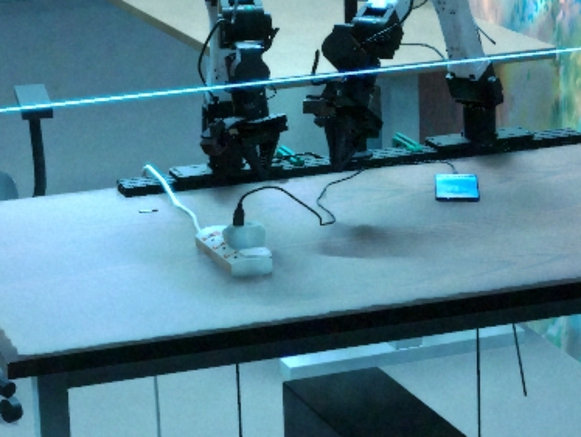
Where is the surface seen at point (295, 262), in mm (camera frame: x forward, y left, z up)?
(3371, -9, -69)

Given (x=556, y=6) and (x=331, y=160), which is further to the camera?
(x=556, y=6)

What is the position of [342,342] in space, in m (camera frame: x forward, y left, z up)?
(3.176, -0.077, -0.185)

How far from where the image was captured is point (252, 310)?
10.320 feet

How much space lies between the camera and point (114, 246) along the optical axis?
348.5 cm

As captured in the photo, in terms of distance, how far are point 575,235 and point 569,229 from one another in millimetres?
37

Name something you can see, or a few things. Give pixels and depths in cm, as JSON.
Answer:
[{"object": "white power adapter", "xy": [253, 230], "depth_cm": 335.1}, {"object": "white socket", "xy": [221, 251], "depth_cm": 336.2}]

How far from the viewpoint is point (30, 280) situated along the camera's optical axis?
331.9 centimetres

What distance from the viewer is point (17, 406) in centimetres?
483.2

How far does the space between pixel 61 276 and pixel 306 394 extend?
627 millimetres

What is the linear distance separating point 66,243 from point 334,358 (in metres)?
1.679

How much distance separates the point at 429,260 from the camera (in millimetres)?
3357

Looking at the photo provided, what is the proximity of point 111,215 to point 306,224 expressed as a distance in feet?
1.145

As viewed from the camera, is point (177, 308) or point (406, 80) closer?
point (177, 308)

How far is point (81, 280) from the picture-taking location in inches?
130.37

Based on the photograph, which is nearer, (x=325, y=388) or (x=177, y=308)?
(x=177, y=308)

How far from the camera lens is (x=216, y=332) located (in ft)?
10.024

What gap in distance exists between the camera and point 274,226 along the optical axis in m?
3.571
